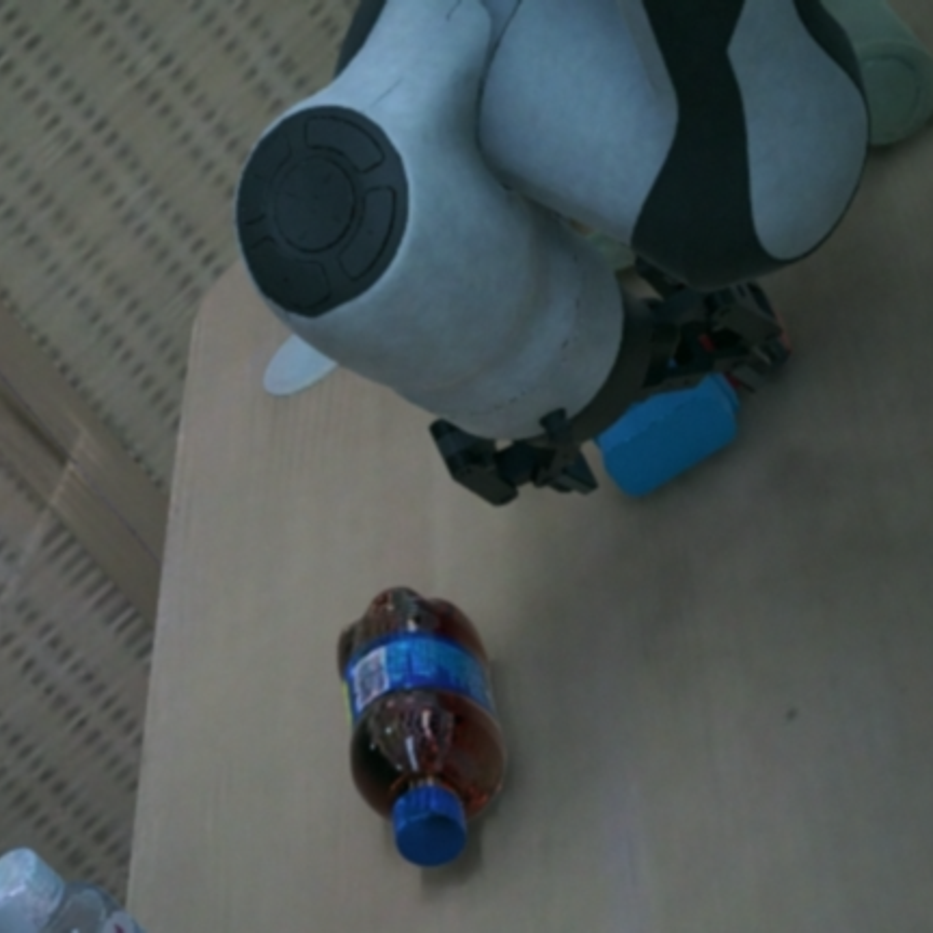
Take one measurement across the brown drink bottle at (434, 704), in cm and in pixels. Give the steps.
Physical size ≈ 6.2 cm
Endpoints: (347, 715), (492, 697)
Size in pixels = √((492 − 347)² + (715 − 697)²) = 146 px
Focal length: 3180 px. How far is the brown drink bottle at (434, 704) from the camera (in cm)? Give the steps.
Distance from the camera = focal length × physical size / size in pixels = 3180 × 6.2 / 146 = 135.0 cm
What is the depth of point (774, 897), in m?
1.170
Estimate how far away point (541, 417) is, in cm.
119.4
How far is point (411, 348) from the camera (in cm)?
110.0
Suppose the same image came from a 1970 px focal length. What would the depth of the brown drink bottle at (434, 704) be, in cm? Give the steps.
Distance from the camera = focal length × physical size / size in pixels = 1970 × 6.2 / 146 = 83.7 cm
